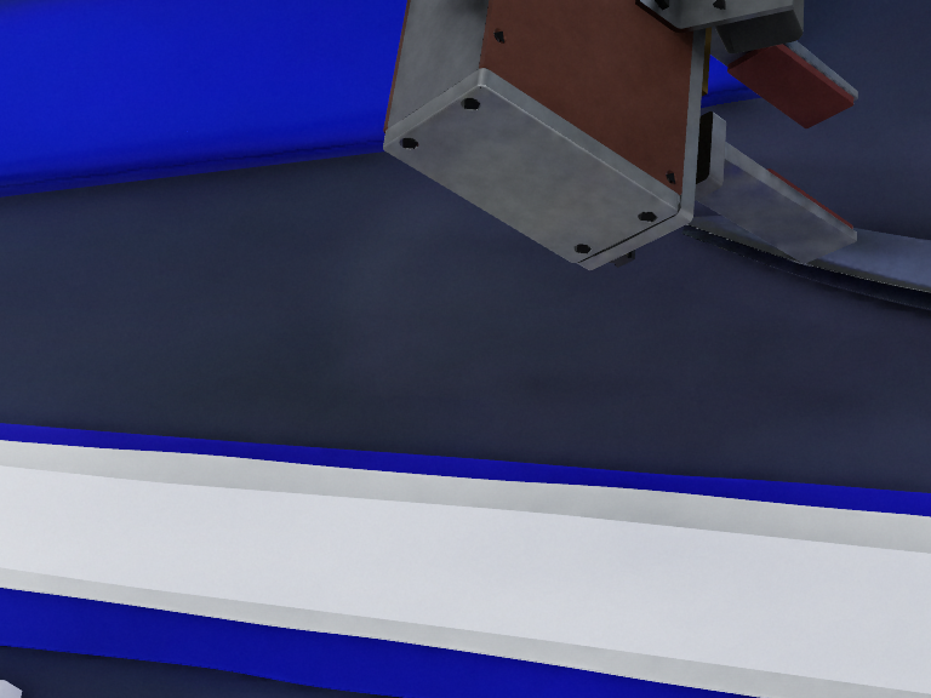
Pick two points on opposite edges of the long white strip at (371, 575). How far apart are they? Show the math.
Actual size ≈ 4.6 cm
Endpoints: (367, 616), (380, 500)
Apparent size = √((380 - 367)² + (616 - 500)²) = 117 px
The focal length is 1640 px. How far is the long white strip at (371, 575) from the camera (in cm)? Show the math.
Distance from the camera = focal length × actual size / apparent size = 1640 × 4.6 / 117 = 64.5 cm
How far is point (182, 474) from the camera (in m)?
0.66
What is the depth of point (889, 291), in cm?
61.9
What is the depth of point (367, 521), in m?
0.63
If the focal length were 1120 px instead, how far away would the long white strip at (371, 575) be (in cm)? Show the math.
Distance from the camera = focal length × actual size / apparent size = 1120 × 4.6 / 117 = 44.0 cm
